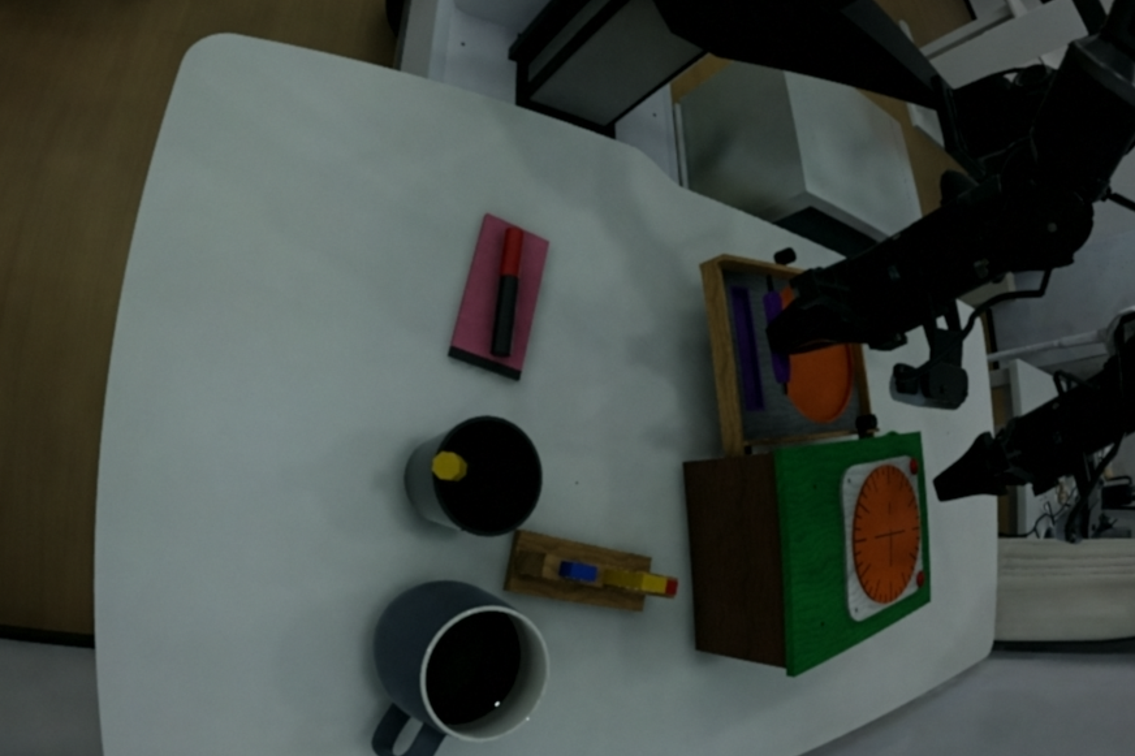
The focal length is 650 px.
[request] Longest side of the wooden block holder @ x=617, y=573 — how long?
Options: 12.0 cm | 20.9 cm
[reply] 12.0 cm
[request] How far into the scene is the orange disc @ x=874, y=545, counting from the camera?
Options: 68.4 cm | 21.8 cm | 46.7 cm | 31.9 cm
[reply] 46.7 cm
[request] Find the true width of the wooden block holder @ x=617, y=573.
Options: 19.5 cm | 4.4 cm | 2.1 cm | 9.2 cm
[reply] 4.4 cm
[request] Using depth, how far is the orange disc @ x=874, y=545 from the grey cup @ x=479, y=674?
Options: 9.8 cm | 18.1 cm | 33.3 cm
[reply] 33.3 cm
